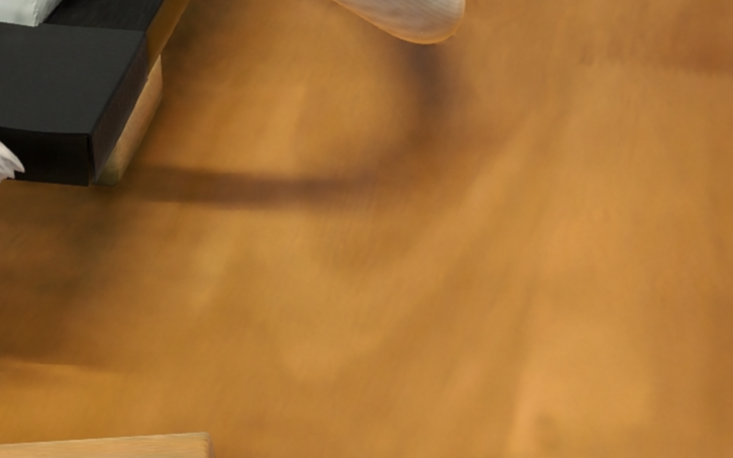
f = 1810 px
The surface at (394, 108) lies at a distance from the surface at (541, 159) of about 48 mm.
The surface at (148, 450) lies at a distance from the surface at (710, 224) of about 191 mm.
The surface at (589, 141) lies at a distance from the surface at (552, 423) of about 128 mm.
